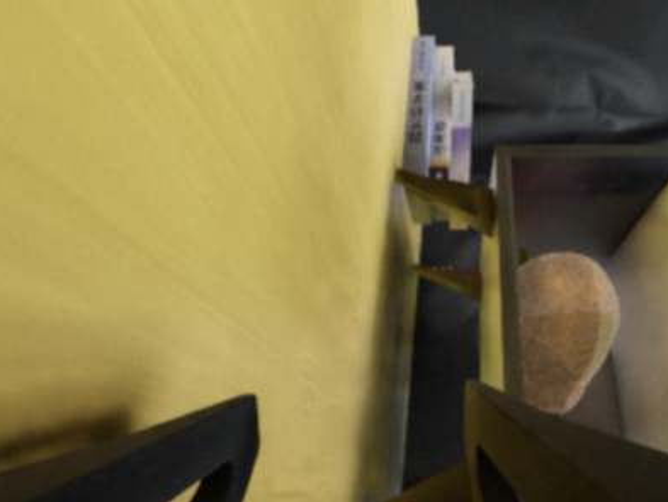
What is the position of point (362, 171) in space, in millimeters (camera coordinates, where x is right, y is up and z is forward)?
(27, 65, 312)

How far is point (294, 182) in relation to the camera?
18.9cm

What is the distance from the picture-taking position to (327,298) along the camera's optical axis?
24.0 centimetres

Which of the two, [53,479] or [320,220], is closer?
[53,479]

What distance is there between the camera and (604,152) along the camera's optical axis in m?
0.37

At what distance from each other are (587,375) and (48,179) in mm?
457

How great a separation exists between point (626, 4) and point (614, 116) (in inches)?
11.67

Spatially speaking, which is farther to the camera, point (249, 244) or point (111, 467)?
point (249, 244)

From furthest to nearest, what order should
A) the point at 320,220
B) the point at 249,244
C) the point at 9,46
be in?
1. the point at 320,220
2. the point at 249,244
3. the point at 9,46

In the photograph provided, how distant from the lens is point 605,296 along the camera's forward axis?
0.35 meters

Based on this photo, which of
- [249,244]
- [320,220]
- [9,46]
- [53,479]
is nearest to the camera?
[53,479]

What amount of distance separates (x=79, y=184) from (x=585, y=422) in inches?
25.13

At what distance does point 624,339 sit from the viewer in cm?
49.3

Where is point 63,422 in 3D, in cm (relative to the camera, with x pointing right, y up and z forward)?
(-5.0, -3.3, 9.0)

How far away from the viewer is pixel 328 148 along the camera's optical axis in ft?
0.76

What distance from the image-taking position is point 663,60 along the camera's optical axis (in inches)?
36.15

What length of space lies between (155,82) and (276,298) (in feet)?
0.31

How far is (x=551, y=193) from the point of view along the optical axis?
0.44 meters

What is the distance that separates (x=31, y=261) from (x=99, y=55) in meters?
0.04

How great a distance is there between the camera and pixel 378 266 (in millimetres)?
385

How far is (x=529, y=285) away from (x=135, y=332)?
391 millimetres

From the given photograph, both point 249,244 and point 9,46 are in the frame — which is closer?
point 9,46

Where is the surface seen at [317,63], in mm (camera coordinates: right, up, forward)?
(-6, 99, 209)
